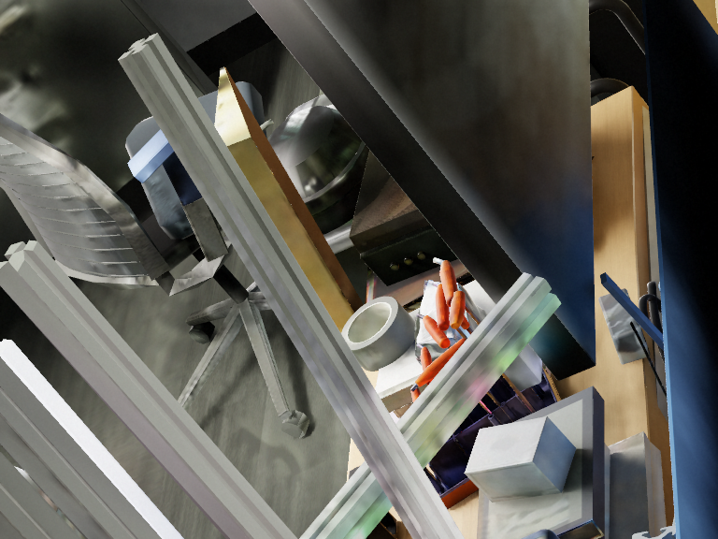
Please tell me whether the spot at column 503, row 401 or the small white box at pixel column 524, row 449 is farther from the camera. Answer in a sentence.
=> Looking at the spot at column 503, row 401 and the small white box at pixel column 524, row 449, the one further back is the spot at column 503, row 401.
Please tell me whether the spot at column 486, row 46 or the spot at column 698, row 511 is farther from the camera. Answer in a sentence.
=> Looking at the spot at column 486, row 46 and the spot at column 698, row 511, the one further back is the spot at column 486, row 46.
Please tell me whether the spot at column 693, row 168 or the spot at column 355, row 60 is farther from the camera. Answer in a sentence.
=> Looking at the spot at column 693, row 168 and the spot at column 355, row 60, the one further back is the spot at column 693, row 168.
